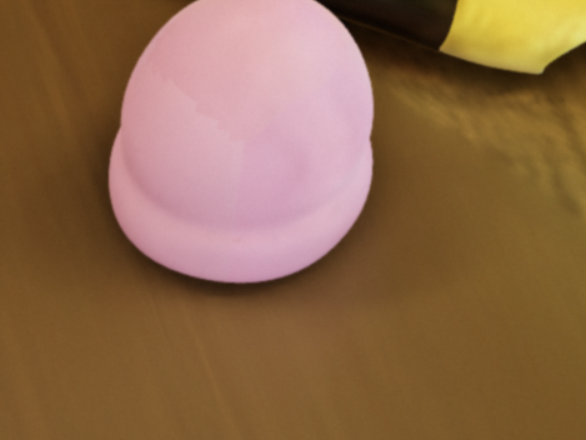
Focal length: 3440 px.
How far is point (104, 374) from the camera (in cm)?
54.0
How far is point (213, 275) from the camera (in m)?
0.550
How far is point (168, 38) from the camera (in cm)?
54.6
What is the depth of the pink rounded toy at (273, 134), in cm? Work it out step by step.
Real size ≈ 4.0 cm
Edges: (118, 131), (369, 136)
Size in pixels = √((369 - 118)² + (136 - 131)²) = 251 px
Distance from the camera = focal length · real size / size in pixels = 3440 · 4.0 / 251 = 54.8 cm
